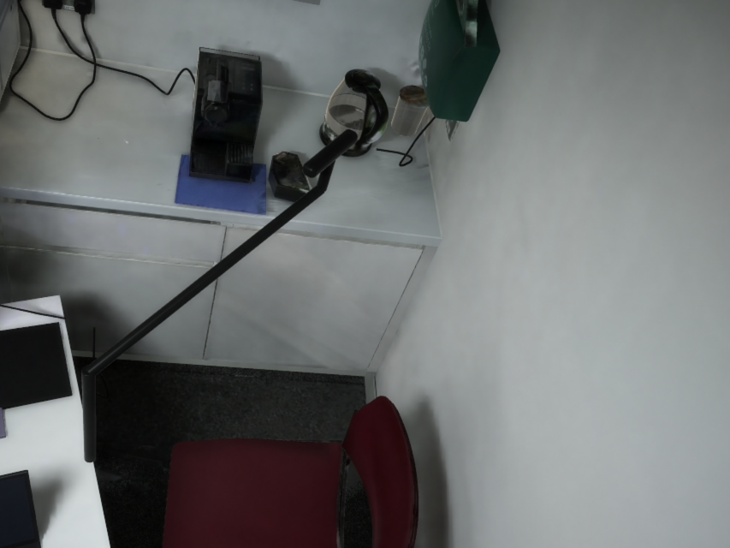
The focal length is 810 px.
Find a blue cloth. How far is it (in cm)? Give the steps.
Pixel: (188, 185)
Opposite edges: (178, 179), (266, 189)
Size in pixels = √((266 − 178)² + (189 − 179)²) = 89 px
Physical size ≈ 24.7 cm
Distance from the camera = focal length × physical size / size in pixels = 810 × 24.7 / 89 = 224.8 cm
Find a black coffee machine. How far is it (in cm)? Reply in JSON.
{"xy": [216, 104], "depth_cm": 212.4}
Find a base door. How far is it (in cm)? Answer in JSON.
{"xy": [311, 290], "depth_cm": 254.7}
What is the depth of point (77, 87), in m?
2.38
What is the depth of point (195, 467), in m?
2.13
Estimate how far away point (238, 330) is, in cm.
269.0
